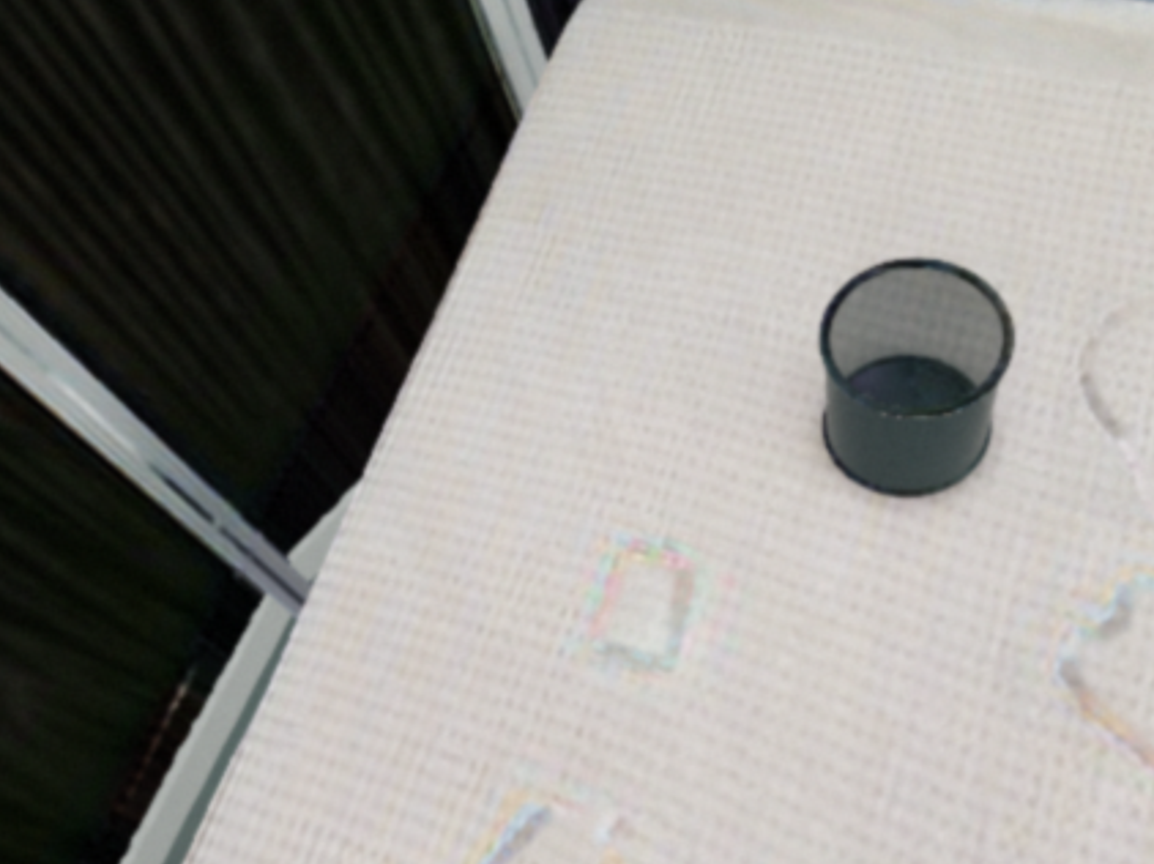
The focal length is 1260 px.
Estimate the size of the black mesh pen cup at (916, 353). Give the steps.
True span ≈ 12.5 cm
Edges: (916, 257), (916, 496)
Apparent span = 496 − 257 = 239 px
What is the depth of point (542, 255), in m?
0.809
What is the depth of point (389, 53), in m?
1.141
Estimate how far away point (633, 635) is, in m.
0.664
